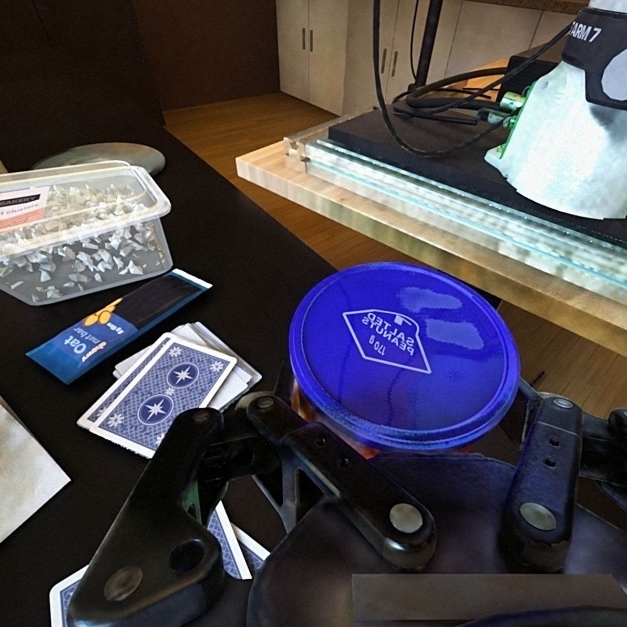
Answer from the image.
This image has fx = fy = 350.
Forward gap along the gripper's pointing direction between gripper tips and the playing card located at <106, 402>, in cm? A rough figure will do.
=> 7 cm
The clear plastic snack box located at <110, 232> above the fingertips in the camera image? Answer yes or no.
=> Yes
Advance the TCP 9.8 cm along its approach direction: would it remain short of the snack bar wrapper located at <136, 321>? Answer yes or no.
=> Yes
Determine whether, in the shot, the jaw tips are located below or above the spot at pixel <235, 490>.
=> Above
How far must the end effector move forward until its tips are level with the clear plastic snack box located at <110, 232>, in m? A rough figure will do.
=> 0.18 m
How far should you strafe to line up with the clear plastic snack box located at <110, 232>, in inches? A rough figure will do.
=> Left by 9 in
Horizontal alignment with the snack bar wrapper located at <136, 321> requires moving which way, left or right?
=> Left
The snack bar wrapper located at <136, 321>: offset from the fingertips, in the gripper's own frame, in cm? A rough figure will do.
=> Left by 19 cm, down by 2 cm and forward by 12 cm
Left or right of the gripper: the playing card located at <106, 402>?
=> Left
